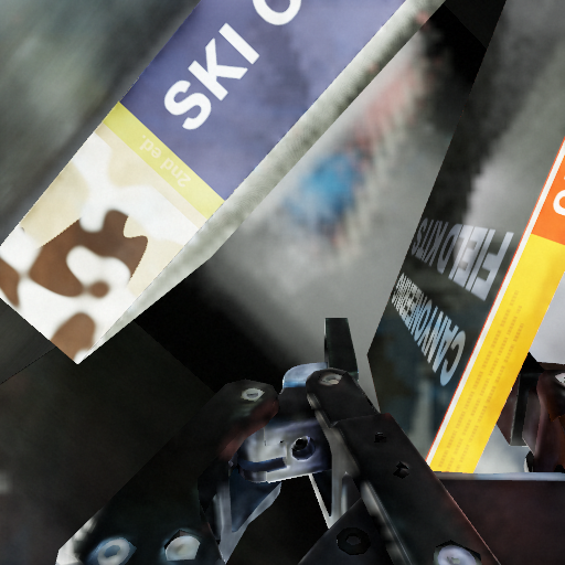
The ski orienteering book at (x=244, y=86) is at a depth of 0.114 m.
The range from the camera to point (x=33, y=164) is 0.109 m.
The distance between the lens and point (x=112, y=523) is 0.081 m.
Judging by eye, point (x=183, y=211) is 0.121 m from the camera.
From point (x=373, y=433) to the ski orienteering book at (x=244, y=86) it is 0.078 m.
